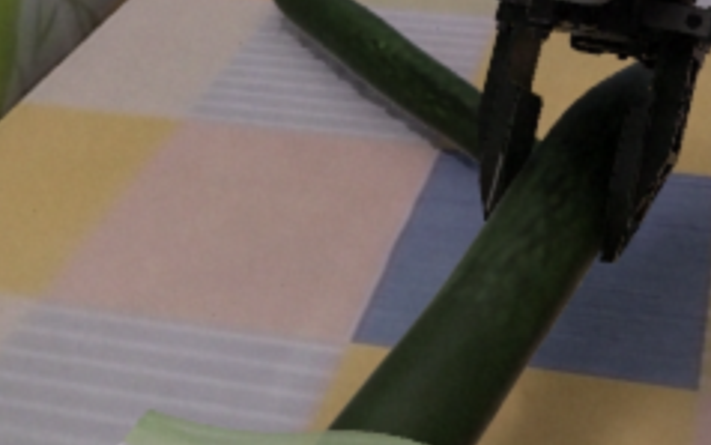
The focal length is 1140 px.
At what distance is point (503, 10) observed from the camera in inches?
15.50

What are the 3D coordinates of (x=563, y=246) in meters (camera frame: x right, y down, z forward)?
(0.067, 0.008, 0.367)

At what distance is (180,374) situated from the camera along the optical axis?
18.42 inches

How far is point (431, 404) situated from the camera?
32.7 cm

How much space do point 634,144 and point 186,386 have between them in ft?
0.669

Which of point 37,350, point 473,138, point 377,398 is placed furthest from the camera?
point 473,138

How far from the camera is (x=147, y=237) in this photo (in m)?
0.543

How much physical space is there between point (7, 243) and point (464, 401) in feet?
0.963

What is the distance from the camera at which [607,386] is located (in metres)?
0.437

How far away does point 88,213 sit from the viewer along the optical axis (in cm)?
56.3

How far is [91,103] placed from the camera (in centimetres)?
64.6

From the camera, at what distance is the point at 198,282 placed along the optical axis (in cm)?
51.3

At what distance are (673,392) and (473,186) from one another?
0.525ft

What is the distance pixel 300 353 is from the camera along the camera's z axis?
1.542 feet

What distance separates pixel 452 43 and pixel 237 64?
124 mm

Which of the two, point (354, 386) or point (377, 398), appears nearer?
point (377, 398)

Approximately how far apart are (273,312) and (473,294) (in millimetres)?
159

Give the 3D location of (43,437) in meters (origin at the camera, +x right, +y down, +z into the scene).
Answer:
(-0.117, 0.082, 0.449)

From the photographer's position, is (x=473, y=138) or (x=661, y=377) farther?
(x=473, y=138)

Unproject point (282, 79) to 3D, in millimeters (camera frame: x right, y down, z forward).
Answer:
(-40, -80, 649)

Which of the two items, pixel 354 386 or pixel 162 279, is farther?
pixel 162 279

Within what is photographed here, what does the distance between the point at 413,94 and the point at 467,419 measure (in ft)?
0.905

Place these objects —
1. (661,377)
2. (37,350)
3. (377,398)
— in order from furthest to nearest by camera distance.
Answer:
(37,350) → (661,377) → (377,398)
